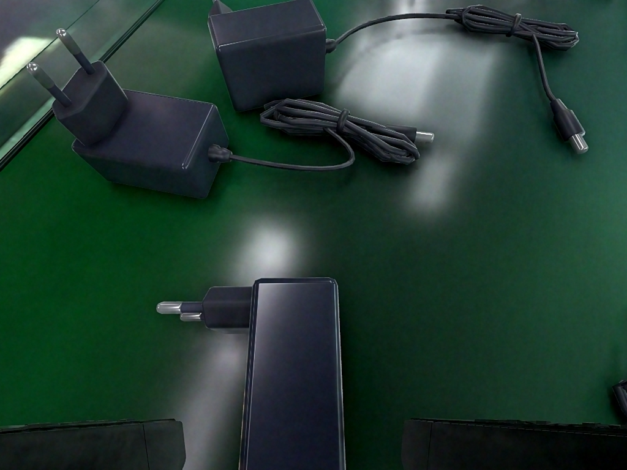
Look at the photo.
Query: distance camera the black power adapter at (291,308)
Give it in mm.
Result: 88 millimetres.
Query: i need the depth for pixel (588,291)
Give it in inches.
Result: 5.1 inches.
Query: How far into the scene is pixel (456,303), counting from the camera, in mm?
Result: 128 millimetres.
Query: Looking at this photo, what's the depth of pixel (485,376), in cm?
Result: 11.7 centimetres.
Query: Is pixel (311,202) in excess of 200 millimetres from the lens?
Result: No.
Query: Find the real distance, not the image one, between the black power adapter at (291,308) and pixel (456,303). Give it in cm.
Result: 8.0 centimetres.
